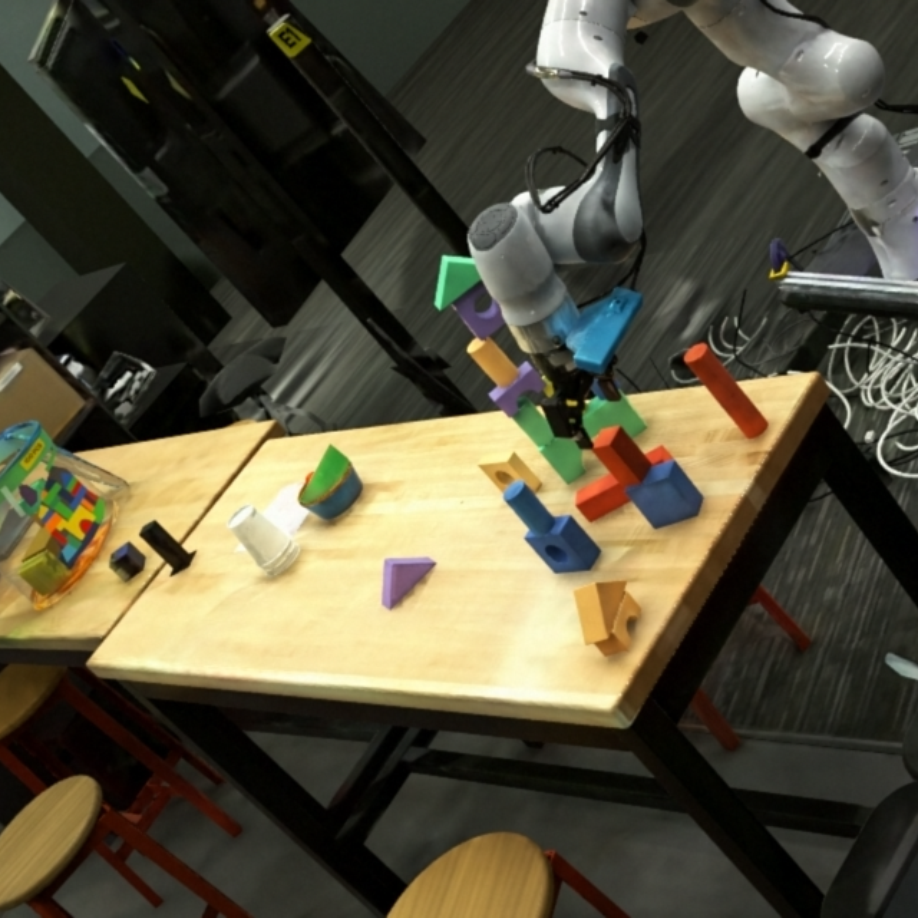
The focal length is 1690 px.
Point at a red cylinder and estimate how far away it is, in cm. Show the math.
Pixel: (720, 387)
Endpoints: (691, 347), (760, 434)
Span in the image = √((760 − 691)² + (434 − 347)²) = 111 px
True span ≈ 15.8 cm
Depth = focal length × true span / span in the image = 1690 × 15.8 / 111 = 240.6 cm
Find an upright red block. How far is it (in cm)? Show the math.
Pixel: (618, 465)
Endpoints: (601, 431), (642, 481)
Span in the image = √((642 − 601)² + (481 − 431)²) = 65 px
True span ≈ 8.7 cm
Depth = focal length × true span / span in the image = 1690 × 8.7 / 65 = 226.2 cm
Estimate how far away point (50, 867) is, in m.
3.39
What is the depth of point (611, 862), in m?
3.41
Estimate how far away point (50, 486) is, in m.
3.56
